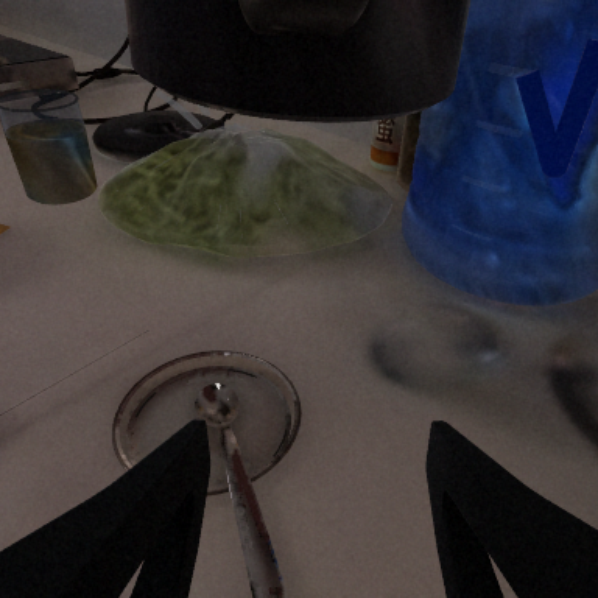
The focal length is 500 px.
How much more must the gripper move forward for its fingers to be level with the silver metal spoon? Tell me briefly.
Answer:
Approximately 1.6 in.
What's the planar correction from the current tool axis to the silver metal spoon? Answer in a sentence.
Answer:
Go 0.8 in left and 4.2 in down.
How far must the end effector travel sideways and vertically to aim directly at the surface at column 584, row 61? Answer in a sentence.
Answer:
That's 5.8 in right and 2.9 in up.
I'd like to know the vertical offset, gripper frame, from my fingers' line to the surface at column 291, row 52. Tell me briefly.
Answer:
Around 3.1 in up, I think.
left/right distance from the fingertips to the surface at column 153, row 207
Tell me briefly.
Answer:
Just about 5.6 in left.
Distance, please: fingertips to the glass cup. Tell me briefly.
Answer:
17.6 in.
